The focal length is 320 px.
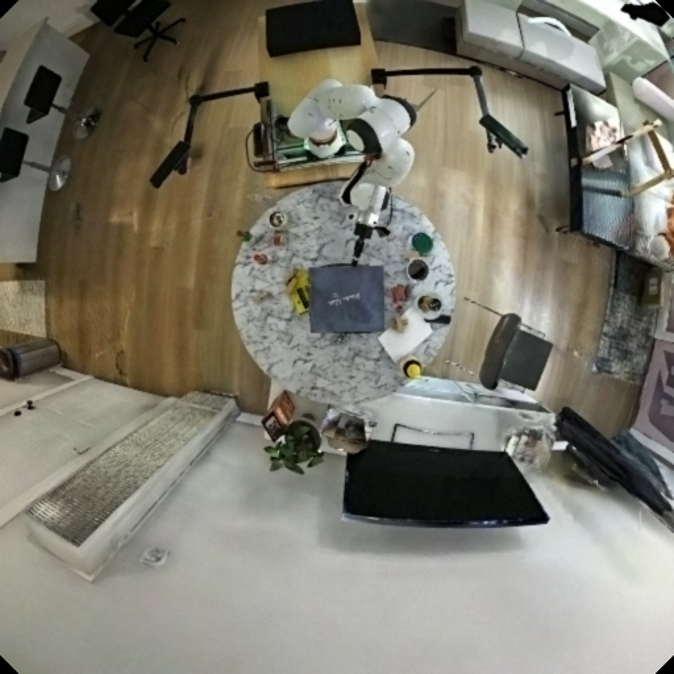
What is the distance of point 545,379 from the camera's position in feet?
7.13

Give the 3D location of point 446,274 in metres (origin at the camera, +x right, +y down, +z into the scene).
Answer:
(0.503, -0.286, 1.386)

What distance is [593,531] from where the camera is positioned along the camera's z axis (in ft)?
3.63

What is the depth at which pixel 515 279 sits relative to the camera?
207.5 centimetres

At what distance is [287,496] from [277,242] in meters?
1.22

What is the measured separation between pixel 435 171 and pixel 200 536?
2541mm

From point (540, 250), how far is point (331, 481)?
2.17 meters

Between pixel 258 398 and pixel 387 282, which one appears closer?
pixel 387 282

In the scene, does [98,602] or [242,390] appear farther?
[242,390]

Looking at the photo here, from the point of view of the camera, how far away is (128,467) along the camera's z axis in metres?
1.17

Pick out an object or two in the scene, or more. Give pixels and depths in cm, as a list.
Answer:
- grey chair (524,360): 167.6 cm
- television (398,474): 135.1 cm
- black box (306,23): 107.5 cm
- white paper napkin (400,341): 143.8 cm
- potted plant (310,433): 141.9 cm

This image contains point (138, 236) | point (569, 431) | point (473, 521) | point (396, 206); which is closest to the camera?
point (473, 521)

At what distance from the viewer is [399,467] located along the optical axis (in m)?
1.40

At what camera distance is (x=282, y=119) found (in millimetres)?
1173

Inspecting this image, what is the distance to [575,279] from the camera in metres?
2.03

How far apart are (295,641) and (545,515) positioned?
1.15 meters

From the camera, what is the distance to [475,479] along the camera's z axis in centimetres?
133.8

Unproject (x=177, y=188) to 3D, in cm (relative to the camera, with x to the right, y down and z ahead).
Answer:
(-125.5, -116.2, 210.7)
